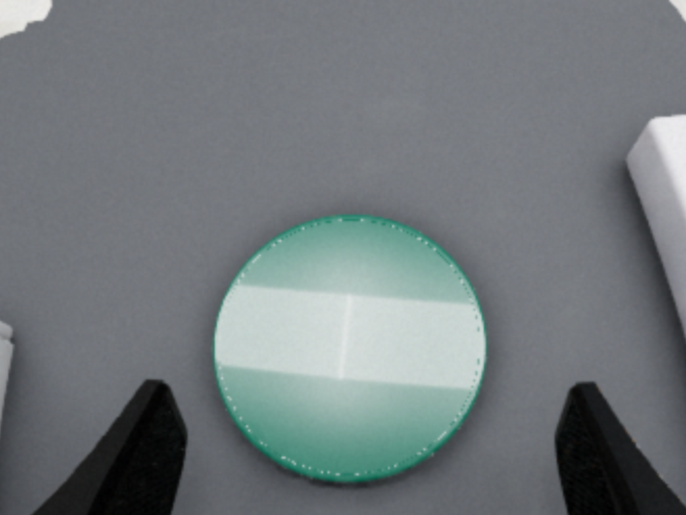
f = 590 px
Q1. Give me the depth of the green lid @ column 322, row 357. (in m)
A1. 0.18

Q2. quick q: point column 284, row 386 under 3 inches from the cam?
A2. no

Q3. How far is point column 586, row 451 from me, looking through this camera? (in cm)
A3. 11

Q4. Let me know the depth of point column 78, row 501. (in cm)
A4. 10

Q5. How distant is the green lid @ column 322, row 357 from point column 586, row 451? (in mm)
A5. 89

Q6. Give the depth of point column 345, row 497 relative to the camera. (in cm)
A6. 17

